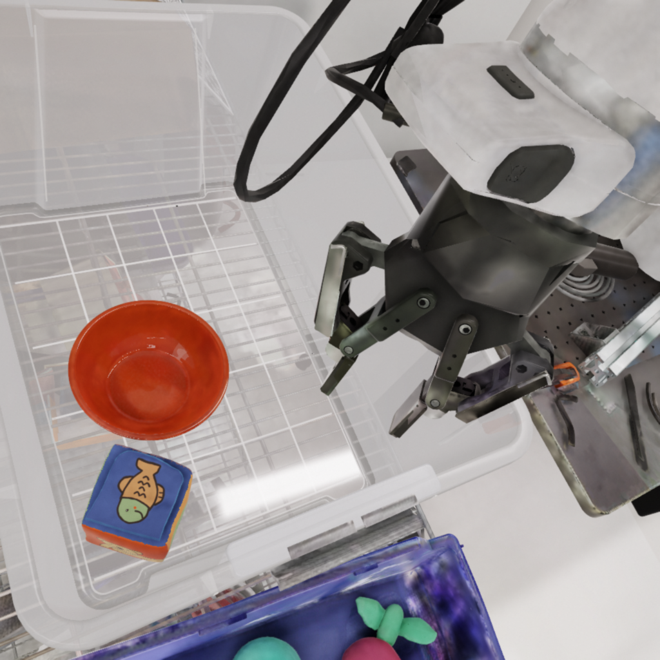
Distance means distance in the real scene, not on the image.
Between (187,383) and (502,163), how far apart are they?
1.747 feet

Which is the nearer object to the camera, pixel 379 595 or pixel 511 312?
pixel 511 312

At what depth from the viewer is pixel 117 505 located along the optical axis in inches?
19.93

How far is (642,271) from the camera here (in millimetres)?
976

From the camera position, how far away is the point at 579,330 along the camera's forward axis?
0.844 meters

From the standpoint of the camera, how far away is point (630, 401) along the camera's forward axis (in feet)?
2.711

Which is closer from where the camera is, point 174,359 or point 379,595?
point 379,595

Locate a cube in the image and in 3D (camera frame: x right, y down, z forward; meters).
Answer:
[118,512], at (-0.181, 0.156, 0.504)

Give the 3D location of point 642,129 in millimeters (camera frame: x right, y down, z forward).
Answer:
(109, -70, 206)

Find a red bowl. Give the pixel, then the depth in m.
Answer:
(164, 359), 0.673 m

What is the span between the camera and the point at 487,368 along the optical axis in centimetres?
34.8

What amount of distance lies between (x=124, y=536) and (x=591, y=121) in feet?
1.533

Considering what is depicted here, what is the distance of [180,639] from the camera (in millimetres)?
452

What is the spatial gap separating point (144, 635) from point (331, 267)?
317mm

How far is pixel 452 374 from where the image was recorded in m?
0.321

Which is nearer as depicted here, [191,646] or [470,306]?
[470,306]

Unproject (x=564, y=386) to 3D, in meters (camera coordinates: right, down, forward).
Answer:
(0.318, 0.076, 0.799)

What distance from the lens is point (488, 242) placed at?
25.4 cm

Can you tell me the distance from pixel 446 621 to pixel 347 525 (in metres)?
0.308
